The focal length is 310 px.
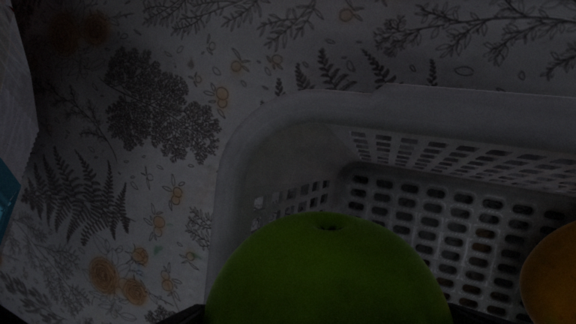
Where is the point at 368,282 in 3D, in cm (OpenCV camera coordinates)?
(2.0, 3.0, 7.7)

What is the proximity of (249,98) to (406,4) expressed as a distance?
125 mm

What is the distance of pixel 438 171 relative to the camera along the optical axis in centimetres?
18.7

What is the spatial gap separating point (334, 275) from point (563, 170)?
0.350 ft

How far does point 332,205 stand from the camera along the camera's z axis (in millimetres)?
222

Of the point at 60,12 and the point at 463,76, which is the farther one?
the point at 60,12

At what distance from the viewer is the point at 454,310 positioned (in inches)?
3.78

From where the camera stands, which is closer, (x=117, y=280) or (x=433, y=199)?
(x=433, y=199)

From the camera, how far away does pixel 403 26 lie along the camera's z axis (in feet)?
0.66

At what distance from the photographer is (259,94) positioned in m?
0.24

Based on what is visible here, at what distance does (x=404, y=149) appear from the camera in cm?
14.1

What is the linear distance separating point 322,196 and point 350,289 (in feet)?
0.52

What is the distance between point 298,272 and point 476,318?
53 mm

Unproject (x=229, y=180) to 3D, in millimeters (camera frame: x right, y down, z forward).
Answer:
(-25, 8, 132)

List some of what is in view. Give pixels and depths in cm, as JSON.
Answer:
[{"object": "white plastic basket", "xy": [267, 143], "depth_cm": 13.2}]

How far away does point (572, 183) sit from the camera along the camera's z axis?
0.473 feet

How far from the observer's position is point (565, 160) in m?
0.11

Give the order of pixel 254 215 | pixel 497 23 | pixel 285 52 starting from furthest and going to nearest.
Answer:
pixel 285 52 > pixel 497 23 > pixel 254 215
